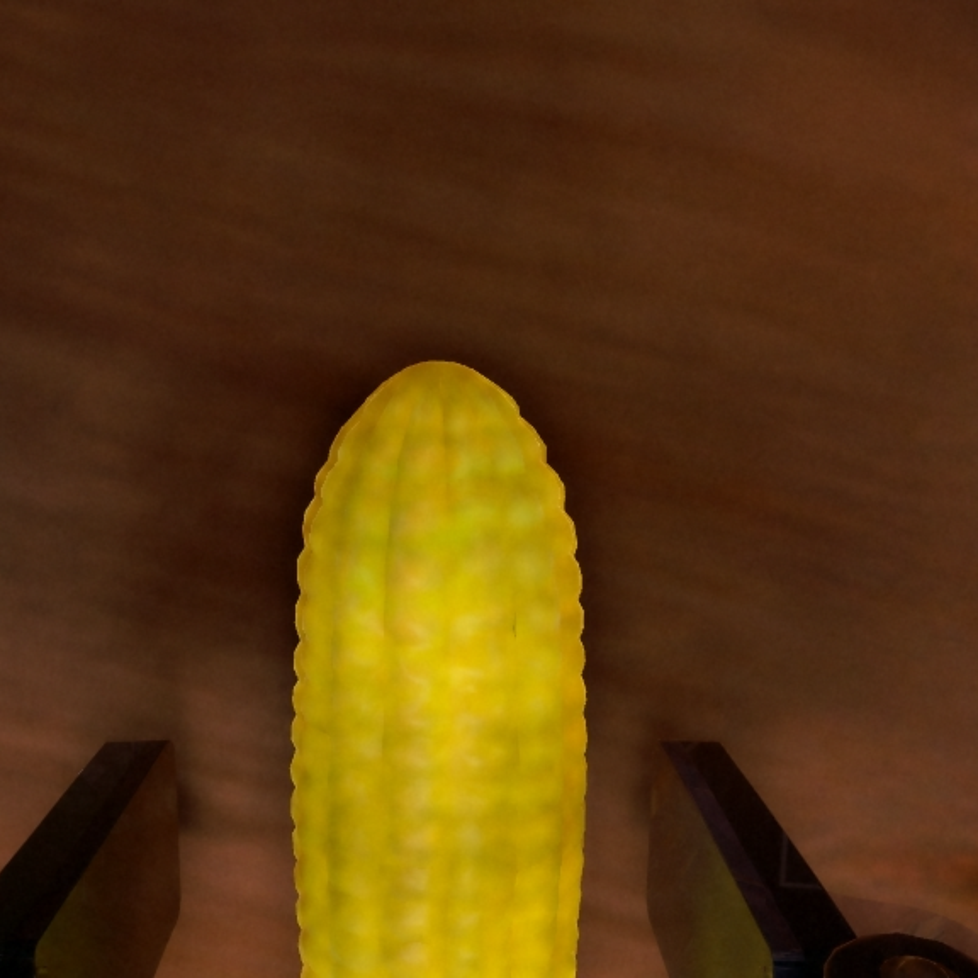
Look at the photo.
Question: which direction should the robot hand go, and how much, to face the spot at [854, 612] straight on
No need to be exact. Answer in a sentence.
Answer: I'd say 5 centimeters right and 2 centimeters up.

